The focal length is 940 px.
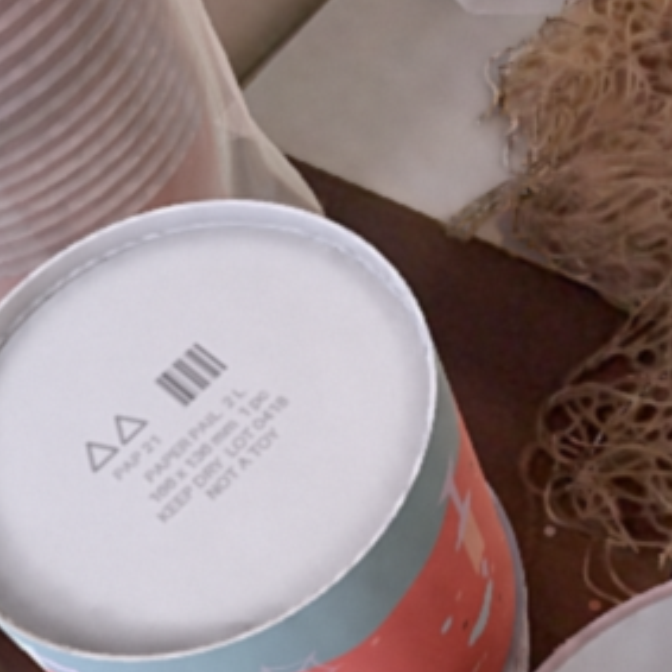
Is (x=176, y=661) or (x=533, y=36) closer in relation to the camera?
(x=176, y=661)

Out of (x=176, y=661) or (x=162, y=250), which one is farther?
(x=162, y=250)

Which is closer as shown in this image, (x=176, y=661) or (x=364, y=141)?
(x=176, y=661)

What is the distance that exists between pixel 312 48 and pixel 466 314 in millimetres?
228

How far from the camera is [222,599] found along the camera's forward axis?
0.205 m

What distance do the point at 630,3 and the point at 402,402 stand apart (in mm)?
374

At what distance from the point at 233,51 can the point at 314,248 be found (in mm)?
392

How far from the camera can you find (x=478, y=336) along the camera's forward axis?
46.9 centimetres

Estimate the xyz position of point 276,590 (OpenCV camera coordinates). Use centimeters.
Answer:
(-1.3, 5.7, 20.4)

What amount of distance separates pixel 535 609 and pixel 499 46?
1.130 feet

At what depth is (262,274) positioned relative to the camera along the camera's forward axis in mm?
259

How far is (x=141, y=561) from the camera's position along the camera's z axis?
0.214m

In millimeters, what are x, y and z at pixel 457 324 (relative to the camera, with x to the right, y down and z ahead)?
(60, -4, 476)

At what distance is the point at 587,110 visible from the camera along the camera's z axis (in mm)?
494

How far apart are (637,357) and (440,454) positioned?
253 millimetres

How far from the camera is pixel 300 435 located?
0.226m

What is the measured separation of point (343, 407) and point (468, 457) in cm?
4.4

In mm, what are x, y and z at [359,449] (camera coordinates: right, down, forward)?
(6, 27, 221)

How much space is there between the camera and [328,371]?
236 millimetres

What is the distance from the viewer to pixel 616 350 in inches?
17.42

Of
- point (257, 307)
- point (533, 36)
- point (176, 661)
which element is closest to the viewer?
point (176, 661)

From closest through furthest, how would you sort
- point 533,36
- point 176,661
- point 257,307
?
1. point 176,661
2. point 257,307
3. point 533,36

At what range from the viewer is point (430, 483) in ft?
0.696
